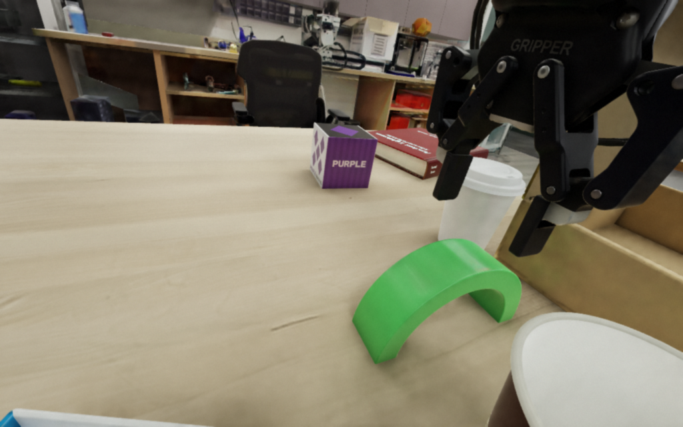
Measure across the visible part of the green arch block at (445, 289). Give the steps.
Real span ~ 12.3 cm
Endpoints: (352, 321), (508, 268)
Span in the image = sqrt((508 - 352)**2 + (321 - 268)**2) = 165 px
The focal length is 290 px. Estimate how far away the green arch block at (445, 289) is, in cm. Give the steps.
Distance from the camera = focal length * real span / span in the image = 290 * 12.3 / 165 = 21.6 cm
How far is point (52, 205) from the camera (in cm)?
31.5
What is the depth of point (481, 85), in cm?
17.4
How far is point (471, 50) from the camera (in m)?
0.194
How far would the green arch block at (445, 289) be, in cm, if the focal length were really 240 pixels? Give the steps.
Distance from the camera = focal length * real span / span in the image = 240 * 12.3 / 165 = 17.9 cm
